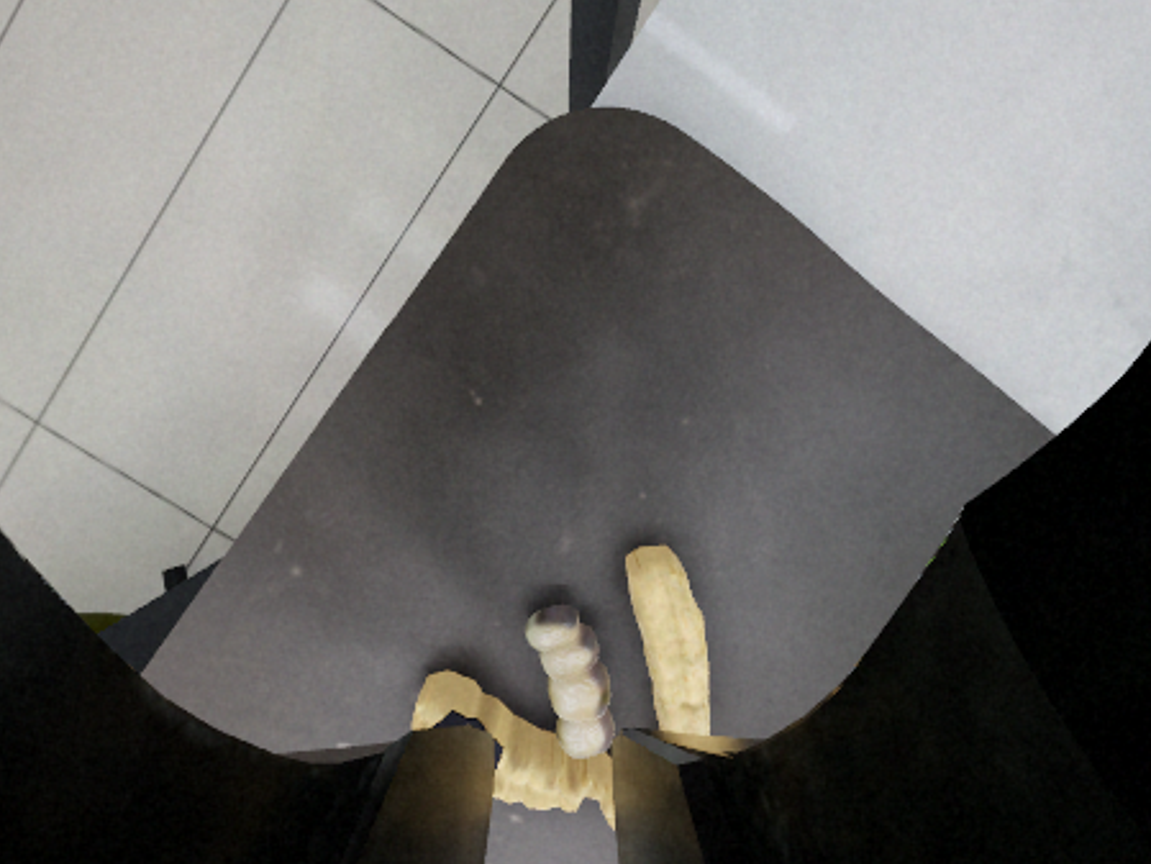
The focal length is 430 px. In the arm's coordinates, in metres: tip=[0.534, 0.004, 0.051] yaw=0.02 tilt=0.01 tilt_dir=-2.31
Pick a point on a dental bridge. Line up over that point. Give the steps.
Dental bridge: pixel (570, 667)
Going straight down, the gripper lands at: (551, 655)
Error right in the picture ≈ 0.004 m
Error up in the picture ≈ -0.003 m
Picture right, in the arm's axes = (cos(yaw), sin(yaw)) = (cos(0.02), sin(0.02)) = (1.000, 0.020)
Picture up, in the arm's axes = (-sin(yaw), cos(yaw)) = (-0.020, 1.000)
Move = error right × picture right + error up × picture up = 0.004 × (1.000, 0.020) + (-0.003) × (-0.020, 1.000) = (0.004, -0.003) m
Goal = tip + move = (0.534, 0.004) + (0.004, -0.003) = (0.538, 0.001) m
Distance to move = √(0.004² + (-0.003)²) = 0.005 m
Lined up before the move (within 0.02 m)? 0.005 < 0.02, so yes
